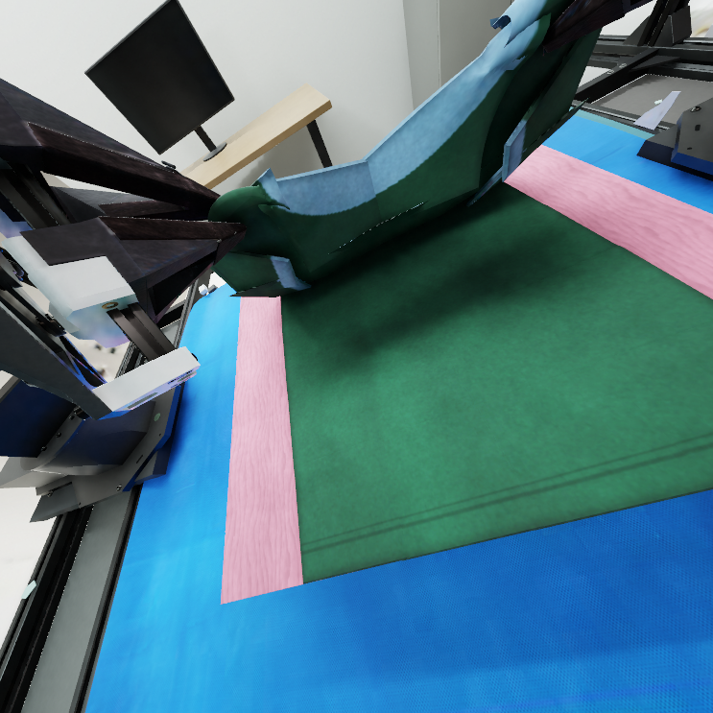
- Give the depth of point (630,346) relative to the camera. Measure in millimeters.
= 126
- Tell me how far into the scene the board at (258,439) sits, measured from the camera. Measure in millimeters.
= 199
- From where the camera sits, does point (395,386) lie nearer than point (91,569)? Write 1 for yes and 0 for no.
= 1
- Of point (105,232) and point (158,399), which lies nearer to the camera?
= point (105,232)
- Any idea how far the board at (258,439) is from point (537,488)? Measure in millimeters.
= 205
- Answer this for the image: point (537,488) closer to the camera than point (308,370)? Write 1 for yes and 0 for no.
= 1
